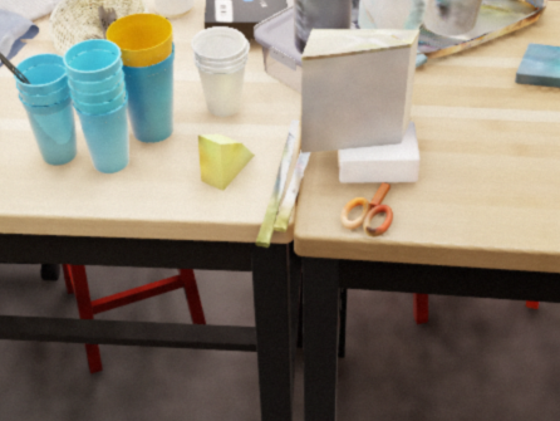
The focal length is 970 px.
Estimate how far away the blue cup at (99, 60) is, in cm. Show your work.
Actual size ≈ 7.8 cm
Edge pixels: (63, 60), (120, 60)
Apparent size = 120 - 63 = 57 px
Distance = focal length · actual size / apparent size = 970 · 7.8 / 57 = 132.7 cm
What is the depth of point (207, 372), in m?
2.27
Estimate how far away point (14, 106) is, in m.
1.50
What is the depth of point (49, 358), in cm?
233.3
